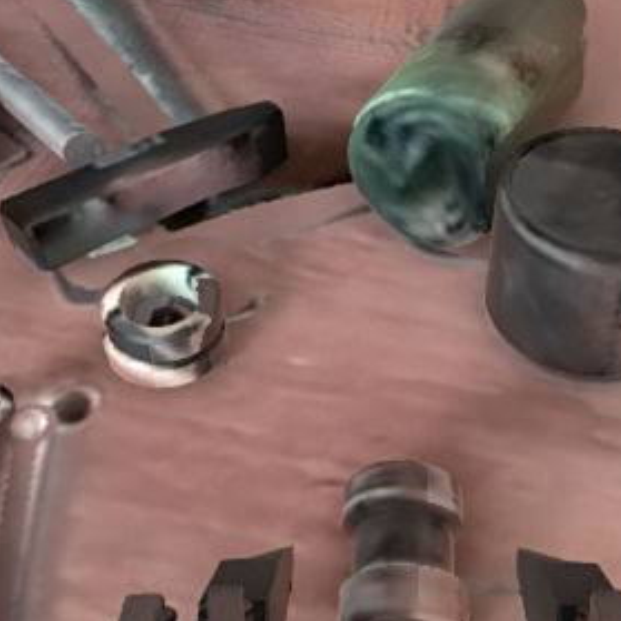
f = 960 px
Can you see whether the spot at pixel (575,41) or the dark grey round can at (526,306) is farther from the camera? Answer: spot at pixel (575,41)
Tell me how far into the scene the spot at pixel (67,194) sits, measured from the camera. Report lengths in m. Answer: 0.346
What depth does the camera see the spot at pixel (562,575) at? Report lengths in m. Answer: 0.183
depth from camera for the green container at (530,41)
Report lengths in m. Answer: 0.349
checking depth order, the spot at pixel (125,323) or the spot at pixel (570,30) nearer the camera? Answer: spot at pixel (125,323)
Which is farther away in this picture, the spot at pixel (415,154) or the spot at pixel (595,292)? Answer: spot at pixel (415,154)
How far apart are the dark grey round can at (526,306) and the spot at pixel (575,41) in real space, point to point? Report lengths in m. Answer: 0.123
